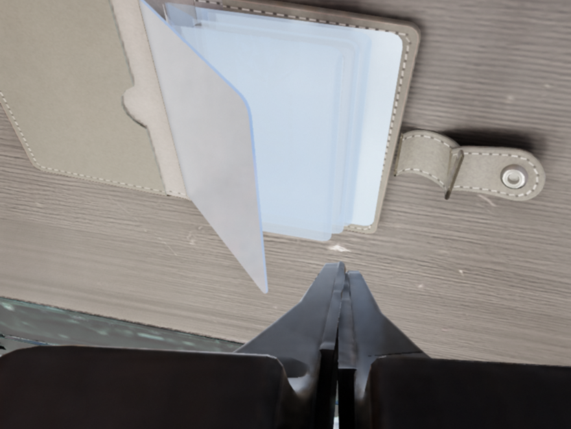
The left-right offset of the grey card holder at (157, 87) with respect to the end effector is 73 millimetres left.
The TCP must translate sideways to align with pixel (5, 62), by 134 millimetres left.
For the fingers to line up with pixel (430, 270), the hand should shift 41 millimetres right.
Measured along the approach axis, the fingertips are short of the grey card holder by 70 millimetres.
